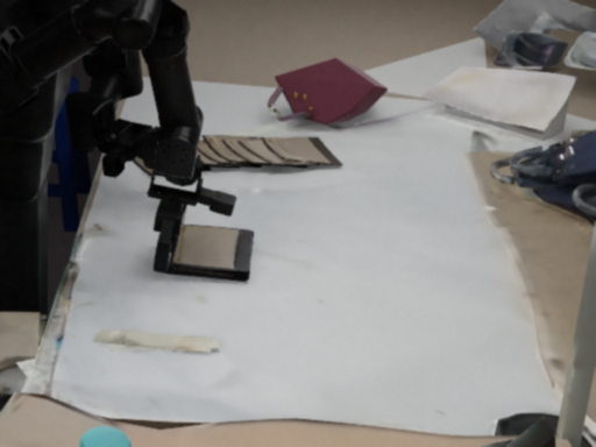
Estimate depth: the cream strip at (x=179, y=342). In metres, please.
About 2.33 metres.
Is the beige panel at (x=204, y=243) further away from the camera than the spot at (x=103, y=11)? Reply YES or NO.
YES.
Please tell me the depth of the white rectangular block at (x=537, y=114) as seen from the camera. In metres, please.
About 3.46 metres.
